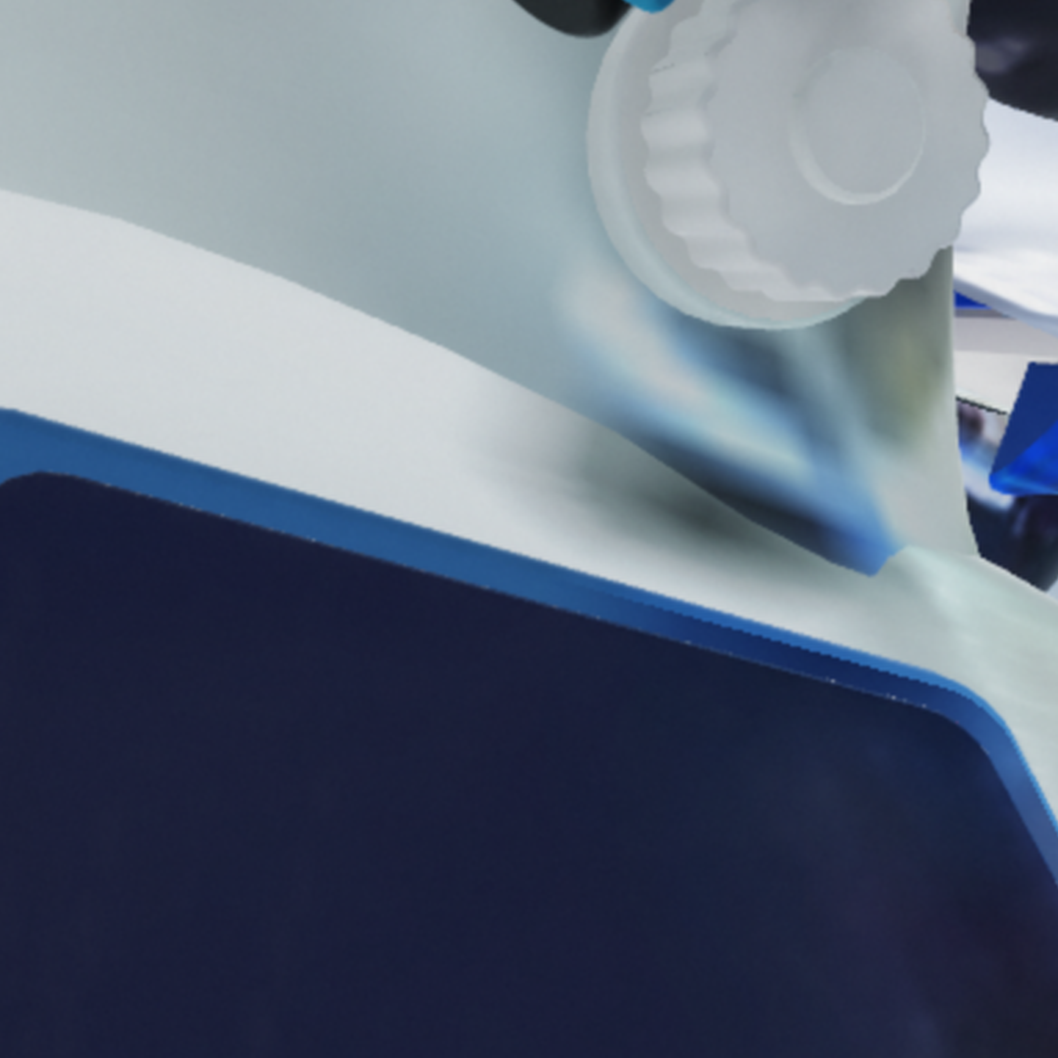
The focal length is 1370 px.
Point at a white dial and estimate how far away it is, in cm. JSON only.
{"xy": [783, 203], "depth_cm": 12.5}
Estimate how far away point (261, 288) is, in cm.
12.7
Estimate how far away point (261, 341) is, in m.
0.128
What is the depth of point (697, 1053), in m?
0.155
